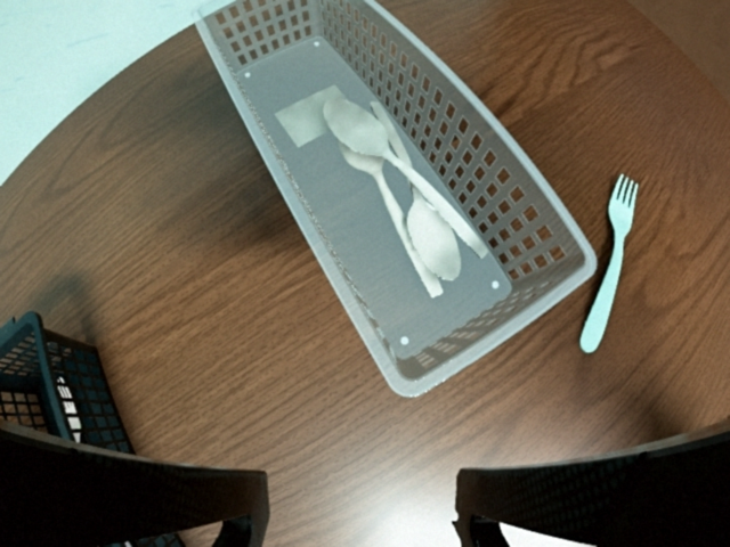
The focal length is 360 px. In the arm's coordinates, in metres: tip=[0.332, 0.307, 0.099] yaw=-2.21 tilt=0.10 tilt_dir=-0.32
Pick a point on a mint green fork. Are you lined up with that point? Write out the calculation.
Mint green fork: pixel (602, 308)
Spot straight below the gripper: (371, 408)
Gap right in the picture ≈ 0.179 m
Gap up in the picture ≈ 0.063 m
Picture right, in the arm's axes = (cos(yaw), sin(yaw)) = (cos(-2.21), sin(-2.21)) = (-0.597, -0.803)
Picture up, in the arm's axes = (-sin(yaw), cos(yaw)) = (0.803, -0.597)
Move = gap right × picture right + gap up × picture up = 0.179 × (-0.597, -0.803) + 0.063 × (0.803, -0.597) = (-0.056, -0.181) m
New position = tip + move = (0.332, 0.307) + (-0.056, -0.181) = (0.276, 0.126) m
Length of the move = √((-0.056)² + (-0.181)²) = 0.189 m
Lined up (within 0.02 m)? 0.189 ≥ 0.02, so no
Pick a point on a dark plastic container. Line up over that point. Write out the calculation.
Dark plastic container: pixel (95, 423)
Spot straight below the gripper: (371, 408)
Gap right in the picture ≈ -0.201 m
Gap up in the picture ≈ -0.027 m
Picture right, in the arm's axes = (cos(yaw), sin(yaw)) = (cos(-2.21), sin(-2.21)) = (-0.597, -0.803)
Picture up, in the arm's axes = (-sin(yaw), cos(yaw)) = (0.803, -0.597)
Move = gap right × picture right + gap up × picture up = -0.201 × (-0.597, -0.803) + (-0.027) × (0.803, -0.597) = (0.098, 0.178) m
New position = tip + move = (0.332, 0.307) + (0.098, 0.178) = (0.430, 0.485) m
Length of the move = √(0.098² + 0.178²) = 0.203 m
Already lined up (within 0.02 m)? 0.203 ≥ 0.02, so no
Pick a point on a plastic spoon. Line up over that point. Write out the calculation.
Plastic spoon: pixel (347, 130)
Spot straight below the gripper: (371, 408)
Gap right in the picture ≈ -0.017 m
Gap up in the picture ≈ 0.203 m
Picture right, in the arm's axes = (cos(yaw), sin(yaw)) = (cos(-2.21), sin(-2.21)) = (-0.597, -0.803)
Picture up, in the arm's axes = (-sin(yaw), cos(yaw)) = (0.803, -0.597)
Move = gap right × picture right + gap up × picture up = -0.017 × (-0.597, -0.803) + 0.203 × (0.803, -0.597) = (0.173, -0.108) m
New position = tip + move = (0.332, 0.307) + (0.173, -0.108) = (0.505, 0.199) m
Length of the move = √(0.173² + (-0.108)²) = 0.204 m
Already lined up (within 0.02 m)? 0.204 ≥ 0.02, so no
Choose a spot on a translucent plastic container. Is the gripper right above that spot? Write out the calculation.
Translucent plastic container: pixel (302, 78)
Spot straight below the gripper: (371, 408)
Gap right in the picture ≈ -0.063 m
Gap up in the picture ≈ 0.284 m
Picture right, in the arm's axes = (cos(yaw), sin(yaw)) = (cos(-2.21), sin(-2.21)) = (-0.597, -0.803)
Picture up, in the arm's axes = (-sin(yaw), cos(yaw)) = (0.803, -0.597)
Move = gap right × picture right + gap up × picture up = -0.063 × (-0.597, -0.803) + 0.284 × (0.803, -0.597) = (0.266, -0.119) m
New position = tip + move = (0.332, 0.307) + (0.266, -0.119) = (0.598, 0.188) m
Length of the move = √(0.266² + (-0.119)²) = 0.291 m
Lined up (within 0.02 m)? 0.291 ≥ 0.02, so no
